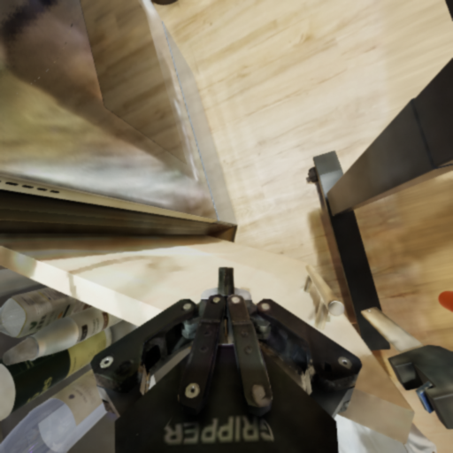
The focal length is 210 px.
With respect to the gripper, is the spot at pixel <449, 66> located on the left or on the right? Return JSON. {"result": "right"}
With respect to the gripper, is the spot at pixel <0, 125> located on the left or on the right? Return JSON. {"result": "left"}
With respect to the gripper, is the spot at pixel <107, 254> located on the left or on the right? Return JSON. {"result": "left"}
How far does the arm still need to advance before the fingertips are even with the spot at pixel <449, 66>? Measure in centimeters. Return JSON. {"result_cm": 5.3}
